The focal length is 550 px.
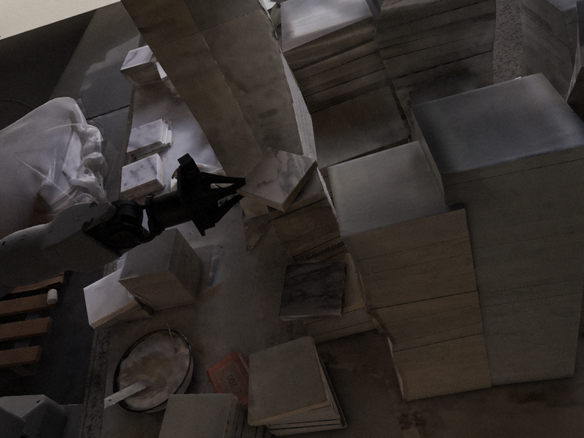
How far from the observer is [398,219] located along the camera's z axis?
0.511 meters

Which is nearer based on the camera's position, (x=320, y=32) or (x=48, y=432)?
(x=320, y=32)

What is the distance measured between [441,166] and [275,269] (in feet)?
2.034

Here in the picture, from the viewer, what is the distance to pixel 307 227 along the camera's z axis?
0.899 m

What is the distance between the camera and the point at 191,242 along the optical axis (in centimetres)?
118.4

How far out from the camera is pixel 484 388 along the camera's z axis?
0.794m

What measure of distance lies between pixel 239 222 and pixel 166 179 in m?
0.289

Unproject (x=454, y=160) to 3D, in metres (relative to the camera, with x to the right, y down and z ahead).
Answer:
(0.142, -0.051, 0.480)

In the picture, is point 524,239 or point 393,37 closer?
point 524,239

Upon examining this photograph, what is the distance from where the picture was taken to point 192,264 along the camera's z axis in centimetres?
109.1

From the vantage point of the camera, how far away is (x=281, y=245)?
109.5 centimetres

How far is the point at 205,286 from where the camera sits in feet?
3.585

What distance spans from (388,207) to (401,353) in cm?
25.7

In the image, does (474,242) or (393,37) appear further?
(393,37)

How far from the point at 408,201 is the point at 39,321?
2079 mm

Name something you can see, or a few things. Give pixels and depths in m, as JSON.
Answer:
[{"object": "marble tile", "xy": [284, 174], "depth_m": 0.888}, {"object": "white tile", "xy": [102, 307], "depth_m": 1.067}]

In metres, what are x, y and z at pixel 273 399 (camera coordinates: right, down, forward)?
(-0.026, 0.253, 0.771)

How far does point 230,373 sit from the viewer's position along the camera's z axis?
914 mm
